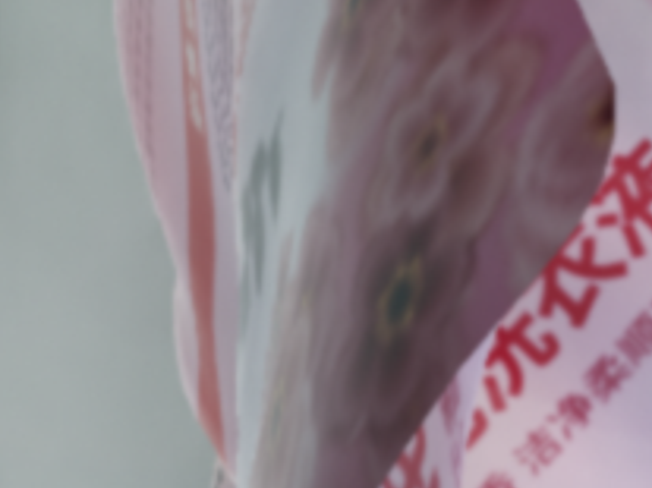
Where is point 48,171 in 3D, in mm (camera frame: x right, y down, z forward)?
(-50, -13, 381)

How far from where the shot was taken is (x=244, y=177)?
0.415 ft

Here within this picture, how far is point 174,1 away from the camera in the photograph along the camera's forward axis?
21.6 cm

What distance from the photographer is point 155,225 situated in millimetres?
380

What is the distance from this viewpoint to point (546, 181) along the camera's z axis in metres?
0.08

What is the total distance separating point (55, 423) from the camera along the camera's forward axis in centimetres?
40.3

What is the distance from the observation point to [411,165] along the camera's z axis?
9.1 centimetres

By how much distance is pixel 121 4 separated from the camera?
0.24 metres

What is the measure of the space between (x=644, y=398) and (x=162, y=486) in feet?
0.38

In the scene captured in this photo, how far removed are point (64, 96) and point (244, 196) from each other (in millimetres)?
252

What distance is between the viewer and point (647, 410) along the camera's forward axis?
32.1 centimetres

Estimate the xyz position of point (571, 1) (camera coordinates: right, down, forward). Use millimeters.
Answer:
(10, -10, 86)

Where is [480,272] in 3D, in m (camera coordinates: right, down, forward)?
(0.006, 0.001, 0.082)

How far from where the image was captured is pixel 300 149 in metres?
0.11
